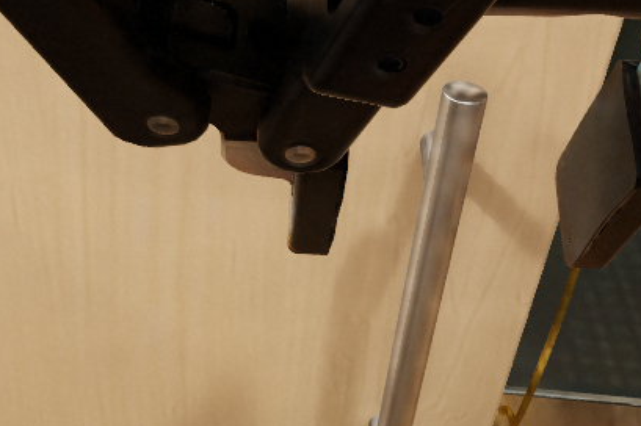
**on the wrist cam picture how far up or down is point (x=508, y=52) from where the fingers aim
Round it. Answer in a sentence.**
In the tool frame, the up-or-down offset from the tool line to point (x=508, y=52) is 8 centimetres up.

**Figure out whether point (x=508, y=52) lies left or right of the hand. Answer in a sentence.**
For alignment with point (x=508, y=52), the direction of travel is right.

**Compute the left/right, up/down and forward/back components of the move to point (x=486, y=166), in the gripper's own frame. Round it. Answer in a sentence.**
The TCP reaches point (x=486, y=166) after a tool-frame translation of 3 centimetres right, 6 centimetres up and 9 centimetres forward.

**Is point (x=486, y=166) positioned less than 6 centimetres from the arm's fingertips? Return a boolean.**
false

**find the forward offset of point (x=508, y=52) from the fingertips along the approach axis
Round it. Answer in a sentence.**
The approach-axis offset between the TCP and point (x=508, y=52) is 5 centimetres.

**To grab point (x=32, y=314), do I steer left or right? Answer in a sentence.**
To bring the tool in line with point (x=32, y=314), nudge it left.

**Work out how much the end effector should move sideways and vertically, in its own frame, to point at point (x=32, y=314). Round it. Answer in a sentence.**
To line the gripper up with point (x=32, y=314) in its own frame, it should move 12 centimetres left and 3 centimetres up.

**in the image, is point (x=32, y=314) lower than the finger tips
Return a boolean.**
True.

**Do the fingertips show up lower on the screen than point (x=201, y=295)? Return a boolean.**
False.

